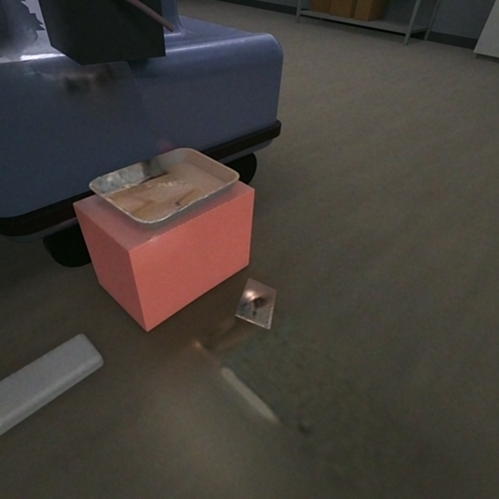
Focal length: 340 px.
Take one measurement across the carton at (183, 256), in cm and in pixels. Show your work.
Physical size ≈ 30.9 cm
Opposite edges: (93, 265), (249, 250)
Apparent size = √((249 − 93)² + (265 − 250)²) = 157 px
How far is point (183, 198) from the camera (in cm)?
59.8
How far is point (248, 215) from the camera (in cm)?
67.2
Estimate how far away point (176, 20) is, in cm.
74.1
